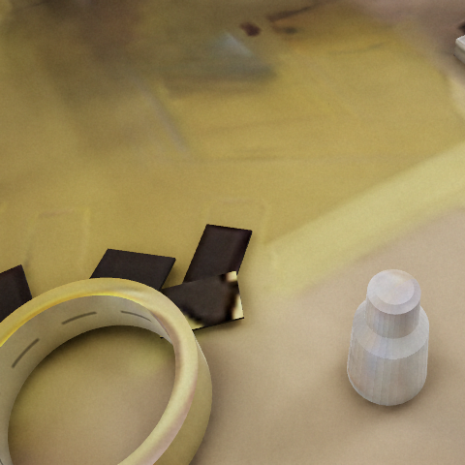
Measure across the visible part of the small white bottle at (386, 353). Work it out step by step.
Physical size ≈ 2.9 cm
Endpoints: (348, 349), (427, 358)
Size in pixels = √((427 − 348)² + (358 − 349)²) = 80 px
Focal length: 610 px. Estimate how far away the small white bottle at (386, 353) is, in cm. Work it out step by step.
Depth = focal length × physical size ÷ size in pixels = 610 × 2.9 ÷ 80 = 22.1 cm
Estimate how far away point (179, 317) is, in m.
0.235
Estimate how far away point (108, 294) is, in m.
0.244
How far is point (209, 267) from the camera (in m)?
0.281
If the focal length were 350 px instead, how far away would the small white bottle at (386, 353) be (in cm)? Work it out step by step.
Depth = focal length × physical size ÷ size in pixels = 350 × 2.9 ÷ 80 = 12.7 cm
